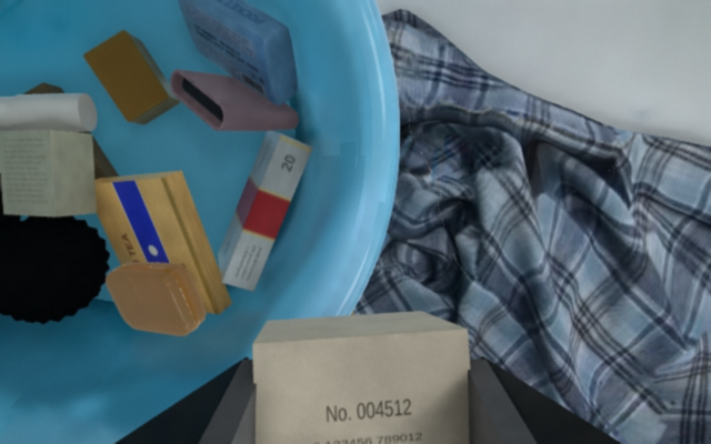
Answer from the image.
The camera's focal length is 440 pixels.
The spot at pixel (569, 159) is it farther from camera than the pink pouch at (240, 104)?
Yes

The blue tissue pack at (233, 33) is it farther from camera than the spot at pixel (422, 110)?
No

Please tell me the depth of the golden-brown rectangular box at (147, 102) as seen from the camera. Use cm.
Maybe 26.8 cm.

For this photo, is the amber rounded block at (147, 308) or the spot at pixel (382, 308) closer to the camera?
That would be the amber rounded block at (147, 308).

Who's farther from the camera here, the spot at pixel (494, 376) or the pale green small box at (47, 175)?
The pale green small box at (47, 175).

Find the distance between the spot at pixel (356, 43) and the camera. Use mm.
It's roughly 185 mm from the lens.

